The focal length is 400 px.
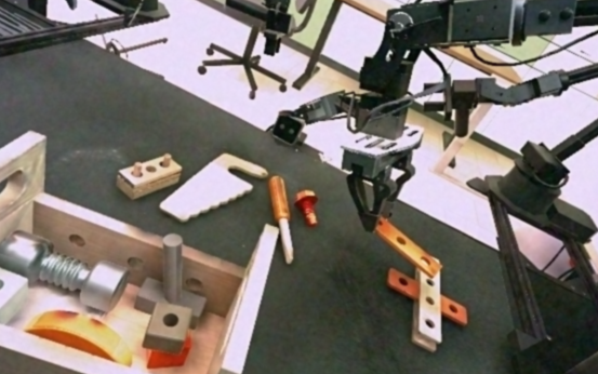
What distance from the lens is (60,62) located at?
62.7 centimetres

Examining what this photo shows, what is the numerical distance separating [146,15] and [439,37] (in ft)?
2.284

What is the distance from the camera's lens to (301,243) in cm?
51.2

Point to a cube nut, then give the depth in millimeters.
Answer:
[172,324], 306 millimeters

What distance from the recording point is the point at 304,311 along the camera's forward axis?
0.429m

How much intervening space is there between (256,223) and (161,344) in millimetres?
237

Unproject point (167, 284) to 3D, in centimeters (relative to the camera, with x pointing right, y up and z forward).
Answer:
(-10.8, -8.0, 32.4)

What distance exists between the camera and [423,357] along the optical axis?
1.453 ft

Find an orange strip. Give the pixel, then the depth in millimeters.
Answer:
(411, 250), 473 millimeters

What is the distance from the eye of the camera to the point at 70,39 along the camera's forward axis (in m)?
0.692

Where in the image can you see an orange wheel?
(103, 345)

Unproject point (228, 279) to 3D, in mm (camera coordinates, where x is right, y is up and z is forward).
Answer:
(-60, -79, 340)

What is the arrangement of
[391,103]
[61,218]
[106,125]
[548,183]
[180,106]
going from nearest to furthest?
[61,218] → [391,103] → [106,125] → [180,106] → [548,183]

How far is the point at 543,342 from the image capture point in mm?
484

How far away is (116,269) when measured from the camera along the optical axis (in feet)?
1.025

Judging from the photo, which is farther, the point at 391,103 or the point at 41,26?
the point at 41,26

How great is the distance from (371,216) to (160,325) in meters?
0.260

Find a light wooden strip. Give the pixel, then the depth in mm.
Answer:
(432,312), 478 mm

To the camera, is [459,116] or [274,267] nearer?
[274,267]

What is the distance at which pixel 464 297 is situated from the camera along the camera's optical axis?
555 mm

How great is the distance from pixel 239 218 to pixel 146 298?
18.8 cm
